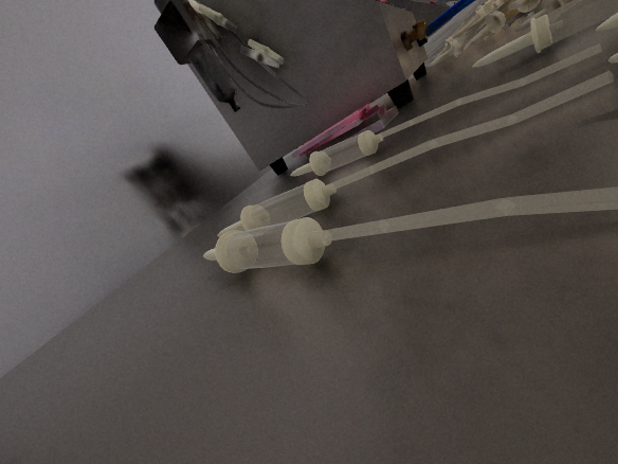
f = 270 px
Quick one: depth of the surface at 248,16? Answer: 27.6 cm.
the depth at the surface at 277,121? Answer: 32.8 cm.
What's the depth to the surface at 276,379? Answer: 5.2 cm.
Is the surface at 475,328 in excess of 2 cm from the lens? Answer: Yes.
